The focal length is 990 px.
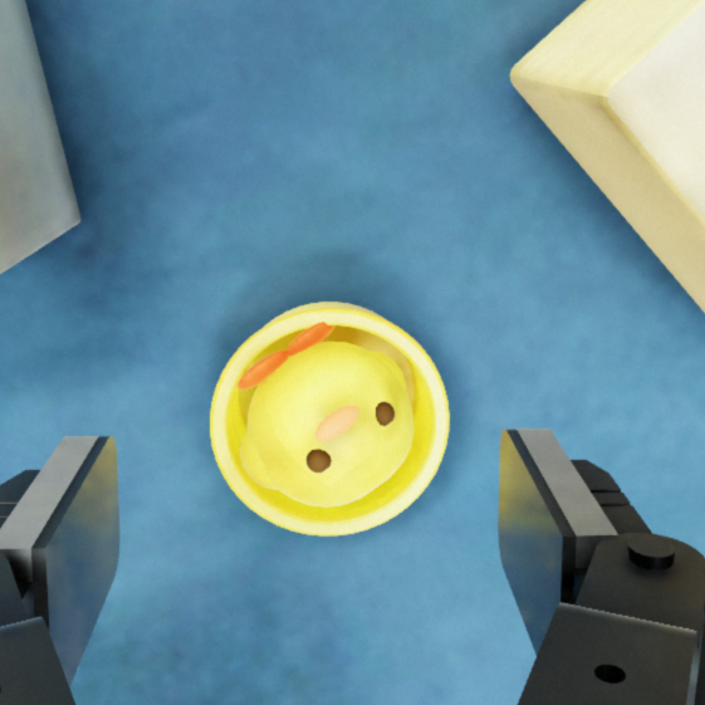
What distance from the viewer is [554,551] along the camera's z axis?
0.404 ft

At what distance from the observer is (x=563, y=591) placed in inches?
4.76

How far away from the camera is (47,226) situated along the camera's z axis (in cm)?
18.1

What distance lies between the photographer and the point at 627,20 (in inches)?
5.99

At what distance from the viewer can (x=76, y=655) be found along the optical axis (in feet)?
0.436

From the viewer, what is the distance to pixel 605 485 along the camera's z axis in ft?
0.464
